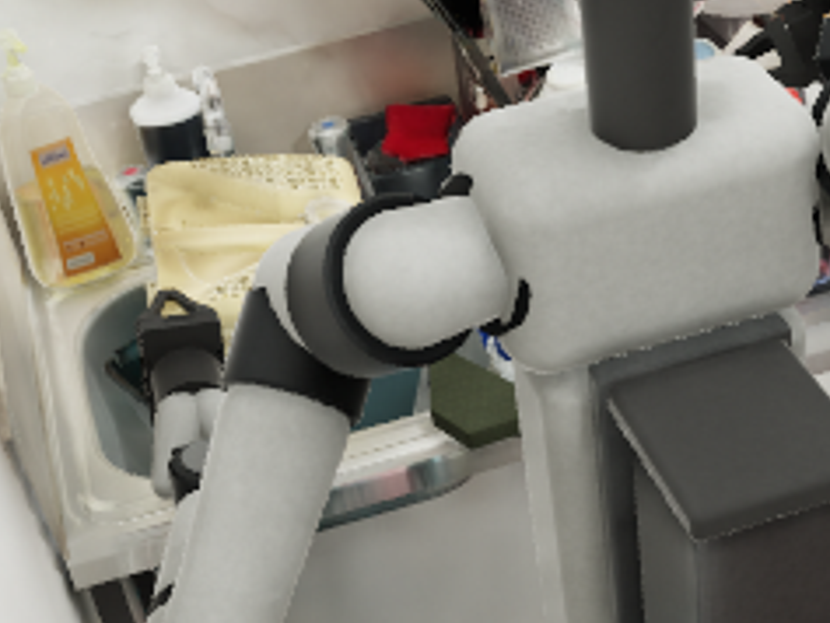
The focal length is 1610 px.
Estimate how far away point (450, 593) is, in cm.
224.8
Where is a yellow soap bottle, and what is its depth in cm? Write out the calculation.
Position in the image: (68, 180)
Opposite edges: (7, 98), (97, 279)
Apparent size = √((97 − 7)² + (279 − 98)²) = 202 px
Actual size ≈ 20.2 cm
Depth = focal length × actual size ÷ apparent size = 1610 × 20.2 ÷ 202 = 161.0 cm
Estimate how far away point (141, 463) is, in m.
1.65
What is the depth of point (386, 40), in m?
1.72
